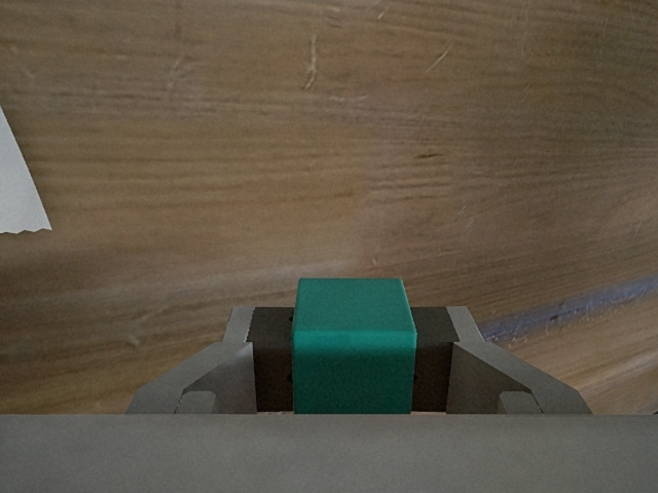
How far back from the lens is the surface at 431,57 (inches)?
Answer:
10.1
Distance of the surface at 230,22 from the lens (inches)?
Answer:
7.8
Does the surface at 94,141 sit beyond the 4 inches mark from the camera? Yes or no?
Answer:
yes
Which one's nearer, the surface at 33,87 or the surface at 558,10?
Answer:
surface at 33,87
